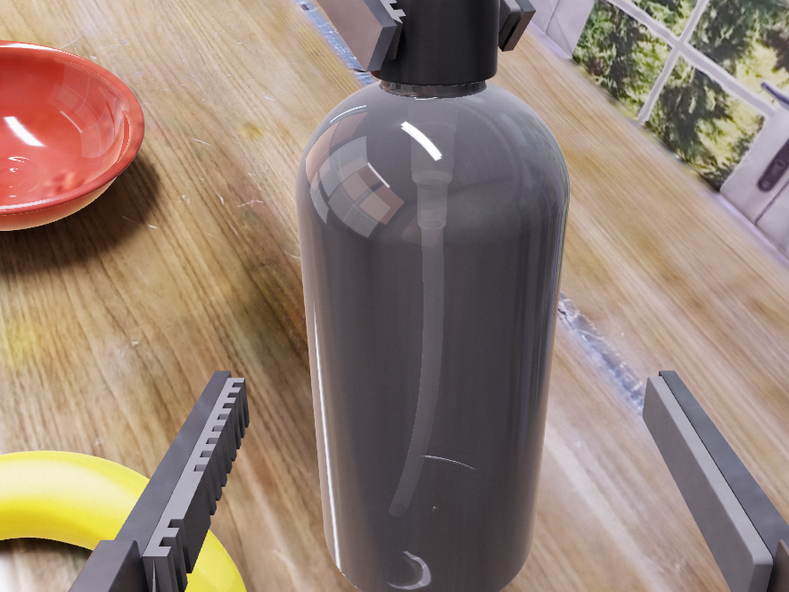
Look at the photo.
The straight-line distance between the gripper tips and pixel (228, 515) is 23.7 centimetres.
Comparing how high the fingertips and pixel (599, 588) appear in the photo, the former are higher.
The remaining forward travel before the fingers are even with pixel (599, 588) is 14.6 centimetres.
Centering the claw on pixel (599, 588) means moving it 9.2 centimetres right and 21.8 centimetres down.
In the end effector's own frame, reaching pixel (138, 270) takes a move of 18.2 centimetres left, 8.0 centimetres down and 26.3 centimetres forward.
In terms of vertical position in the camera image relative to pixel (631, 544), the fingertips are further up.
